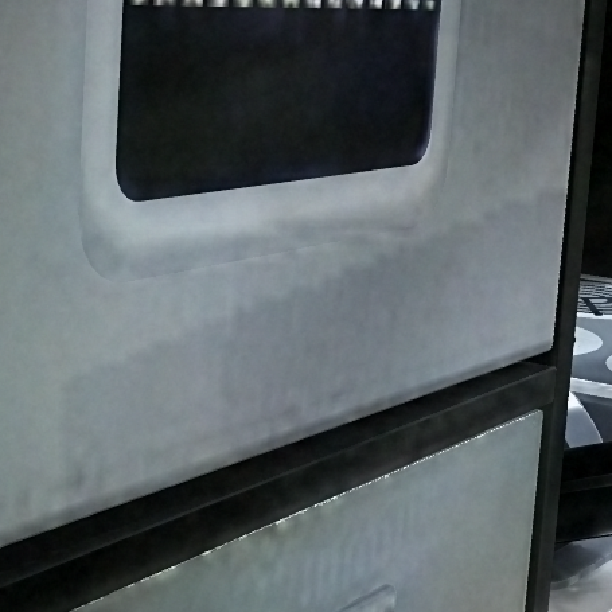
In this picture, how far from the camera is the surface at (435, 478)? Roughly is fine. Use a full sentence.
As far as I can tell, the surface at (435, 478) is 45 centimeters from the camera.
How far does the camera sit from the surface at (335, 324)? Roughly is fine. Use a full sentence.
From where the picture was taken, the surface at (335, 324) is about 40 centimeters away.
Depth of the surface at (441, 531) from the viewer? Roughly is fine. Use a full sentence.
The camera sees the surface at (441, 531) at a depth of 46 centimeters.
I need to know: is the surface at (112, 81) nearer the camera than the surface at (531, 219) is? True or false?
True.
